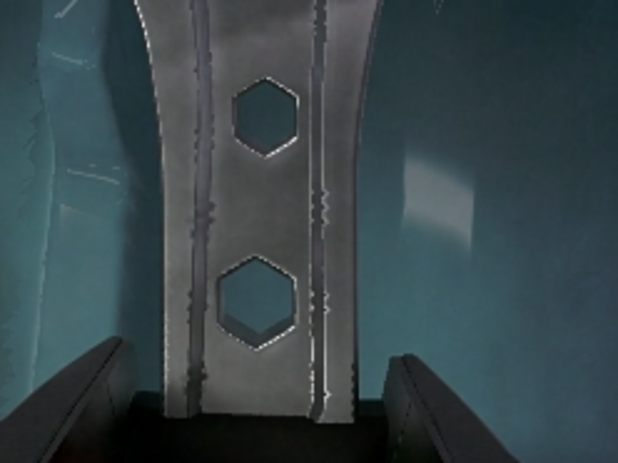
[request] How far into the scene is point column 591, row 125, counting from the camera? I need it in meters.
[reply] 0.265m
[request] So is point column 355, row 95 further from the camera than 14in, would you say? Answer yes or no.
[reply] no
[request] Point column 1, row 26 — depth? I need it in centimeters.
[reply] 30.0cm
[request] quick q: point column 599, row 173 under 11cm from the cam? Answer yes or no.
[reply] no
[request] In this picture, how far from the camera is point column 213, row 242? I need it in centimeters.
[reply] 14.6cm
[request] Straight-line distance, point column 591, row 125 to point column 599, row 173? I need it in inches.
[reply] 0.4in
